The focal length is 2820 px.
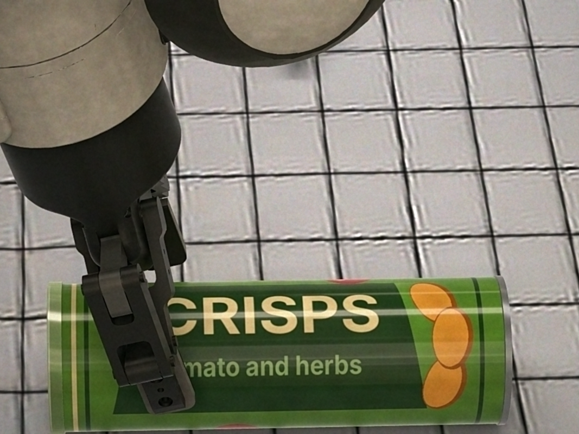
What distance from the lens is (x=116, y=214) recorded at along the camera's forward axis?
1.191 m

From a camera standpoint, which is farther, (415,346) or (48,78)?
(415,346)

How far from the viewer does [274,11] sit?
1.029 m

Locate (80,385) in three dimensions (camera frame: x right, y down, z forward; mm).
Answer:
(-94, 76, 1272)

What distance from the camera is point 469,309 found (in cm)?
128.6

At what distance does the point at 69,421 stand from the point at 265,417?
0.089 m

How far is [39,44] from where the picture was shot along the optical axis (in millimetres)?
1117

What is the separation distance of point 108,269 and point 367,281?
0.162 m

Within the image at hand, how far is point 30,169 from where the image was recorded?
1180mm

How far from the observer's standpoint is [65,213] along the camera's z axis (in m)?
1.192

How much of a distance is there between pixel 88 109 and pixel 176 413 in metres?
0.195

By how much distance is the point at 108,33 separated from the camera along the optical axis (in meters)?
1.129

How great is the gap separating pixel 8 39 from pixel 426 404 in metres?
0.289

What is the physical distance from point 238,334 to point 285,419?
0.047 meters

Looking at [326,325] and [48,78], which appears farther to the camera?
[326,325]

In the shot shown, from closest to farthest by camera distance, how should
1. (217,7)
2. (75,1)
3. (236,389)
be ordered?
(217,7)
(75,1)
(236,389)

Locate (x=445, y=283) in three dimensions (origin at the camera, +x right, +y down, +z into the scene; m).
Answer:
(0.072, 0.031, 1.300)

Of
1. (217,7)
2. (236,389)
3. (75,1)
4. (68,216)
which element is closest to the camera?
(217,7)

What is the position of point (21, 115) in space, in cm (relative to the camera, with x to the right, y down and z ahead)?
(-10.9, -4.1, 114.3)

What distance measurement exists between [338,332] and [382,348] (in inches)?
0.84

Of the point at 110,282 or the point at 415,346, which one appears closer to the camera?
the point at 110,282

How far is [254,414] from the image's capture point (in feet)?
4.219

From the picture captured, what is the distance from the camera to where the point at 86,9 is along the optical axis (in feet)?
3.669
